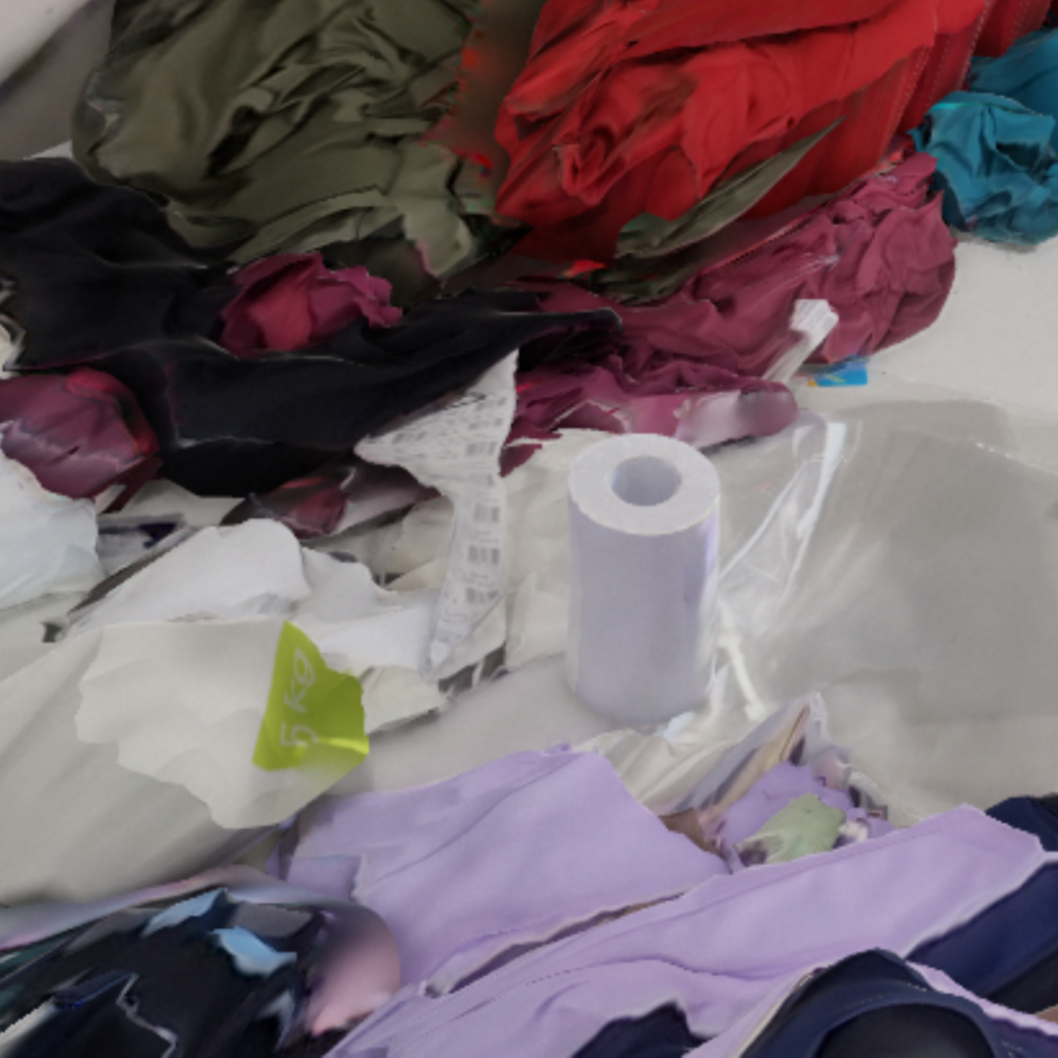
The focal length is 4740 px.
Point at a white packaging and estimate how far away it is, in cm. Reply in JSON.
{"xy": [78, 780], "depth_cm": 270.8}
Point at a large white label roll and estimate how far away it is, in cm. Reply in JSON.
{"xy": [641, 499], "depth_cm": 283.6}
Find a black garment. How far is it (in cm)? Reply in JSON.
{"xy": [76, 305], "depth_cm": 301.9}
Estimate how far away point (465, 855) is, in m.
2.704
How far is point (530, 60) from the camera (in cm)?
318.6
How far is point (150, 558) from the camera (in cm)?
294.1
